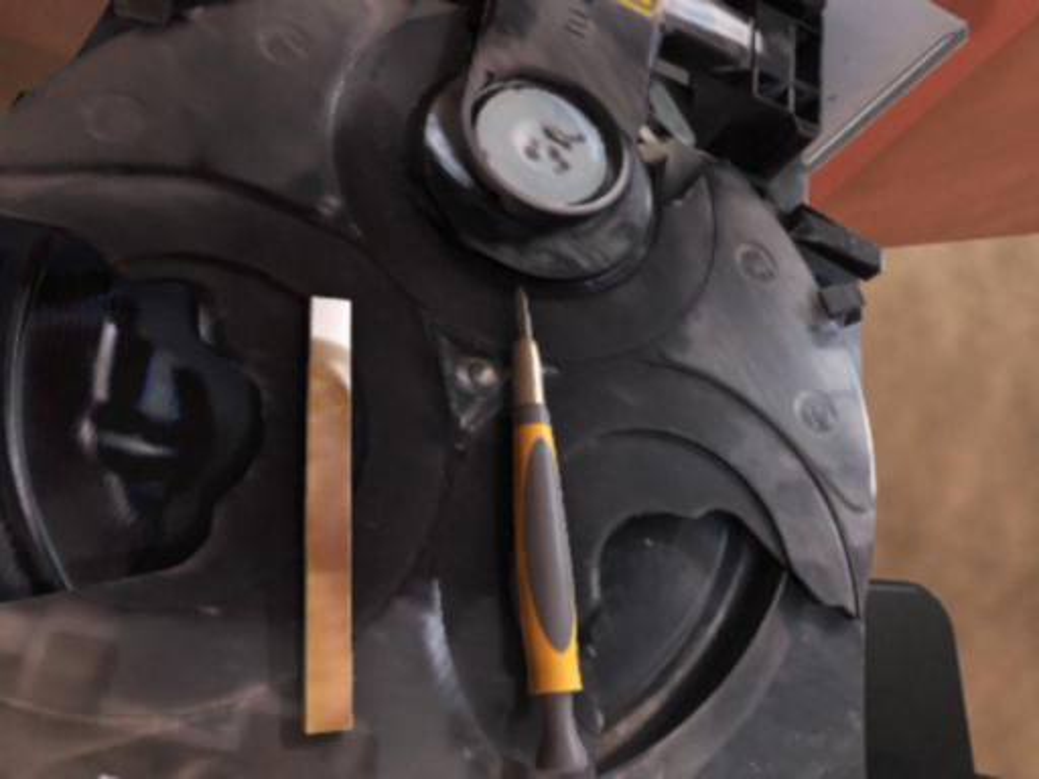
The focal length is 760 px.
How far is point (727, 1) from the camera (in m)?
0.280
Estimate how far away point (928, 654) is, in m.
0.997
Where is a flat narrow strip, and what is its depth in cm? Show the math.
Position in the image: (323, 469)
Endpoints: (326, 298), (326, 732)
Size in pixels = 732 - 298 = 434 px
Actual size ≈ 9.5 cm
Distance from the camera = focal length × actual size / size in pixels = 760 × 9.5 / 434 = 16.6 cm
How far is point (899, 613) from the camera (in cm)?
100.1
